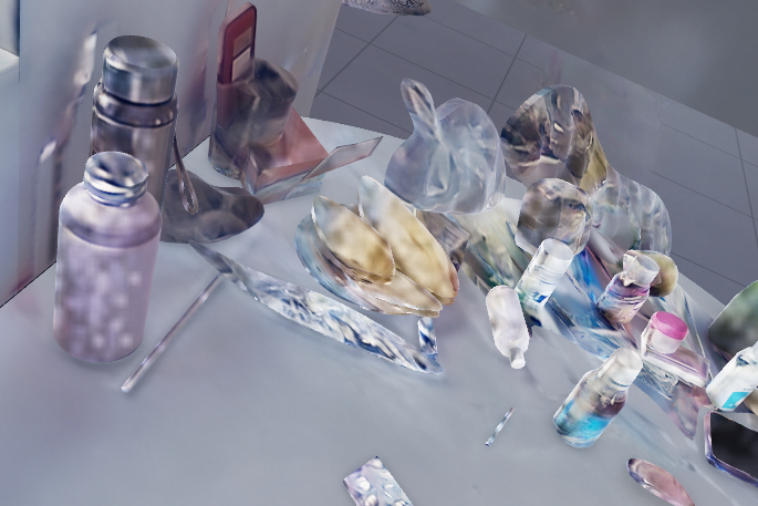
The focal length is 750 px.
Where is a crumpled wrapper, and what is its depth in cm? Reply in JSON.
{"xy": [314, 313], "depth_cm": 76.1}
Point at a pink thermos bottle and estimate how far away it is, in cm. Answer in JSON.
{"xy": [87, 262], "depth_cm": 57.4}
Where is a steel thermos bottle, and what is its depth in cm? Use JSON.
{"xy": [135, 95], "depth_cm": 60.0}
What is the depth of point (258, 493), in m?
0.61
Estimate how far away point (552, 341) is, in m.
0.88
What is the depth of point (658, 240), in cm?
109.1
